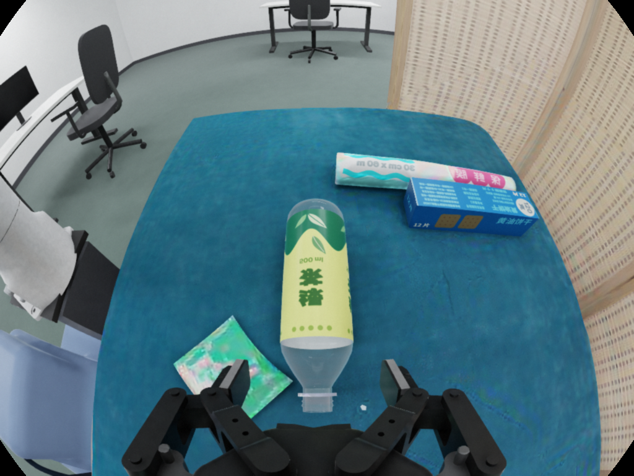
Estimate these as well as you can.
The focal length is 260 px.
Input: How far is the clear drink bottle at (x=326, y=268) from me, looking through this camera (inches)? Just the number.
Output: 9.1
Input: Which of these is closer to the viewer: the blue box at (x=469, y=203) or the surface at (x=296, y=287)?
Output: surface at (x=296, y=287)
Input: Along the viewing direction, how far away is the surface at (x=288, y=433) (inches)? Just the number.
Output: 3.2
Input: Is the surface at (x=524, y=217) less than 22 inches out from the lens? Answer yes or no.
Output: yes
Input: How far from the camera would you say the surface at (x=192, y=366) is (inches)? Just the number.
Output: 9.1
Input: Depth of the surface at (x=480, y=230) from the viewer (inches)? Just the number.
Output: 12.7
